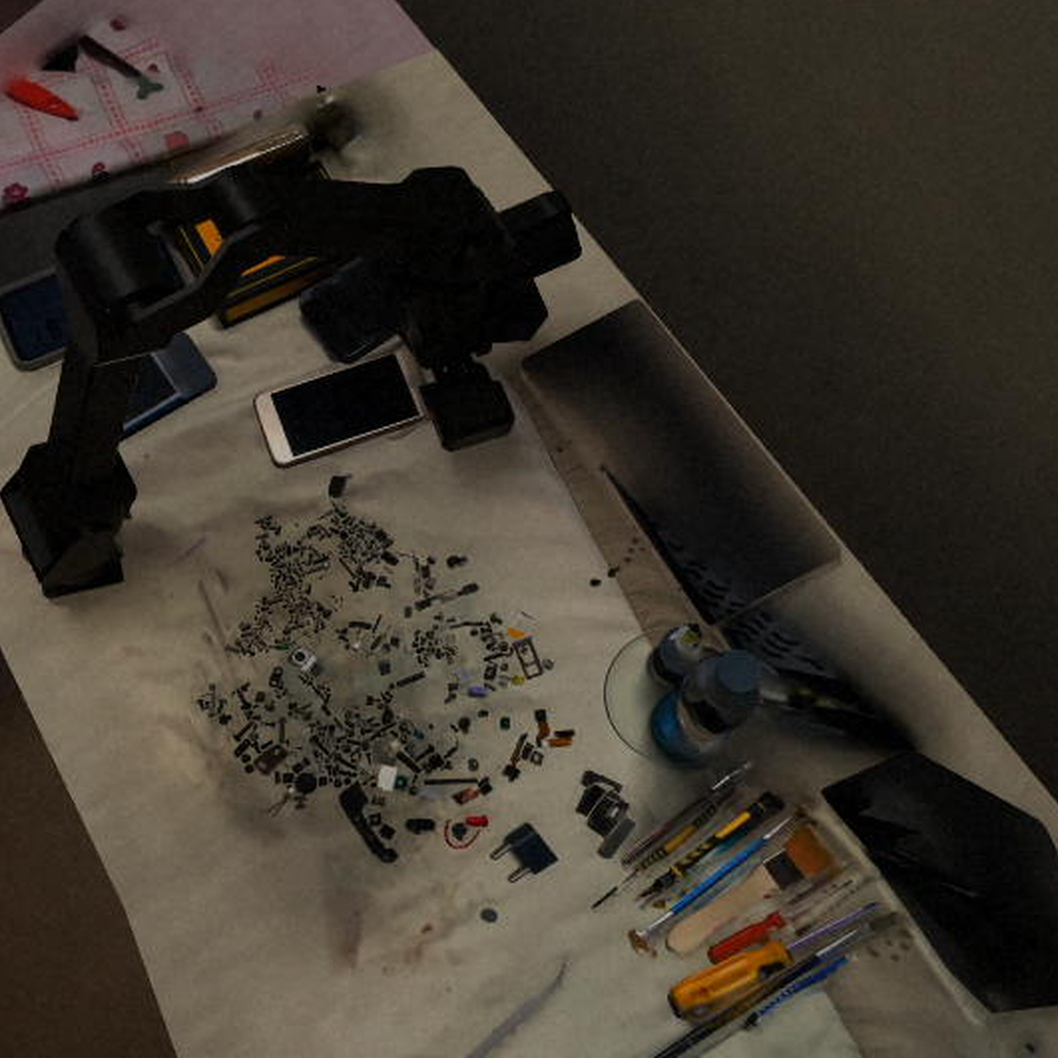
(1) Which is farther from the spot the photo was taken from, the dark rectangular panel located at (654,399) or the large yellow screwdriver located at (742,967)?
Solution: The dark rectangular panel.
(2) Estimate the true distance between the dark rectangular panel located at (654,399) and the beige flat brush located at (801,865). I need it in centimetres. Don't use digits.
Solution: Forty centimetres.
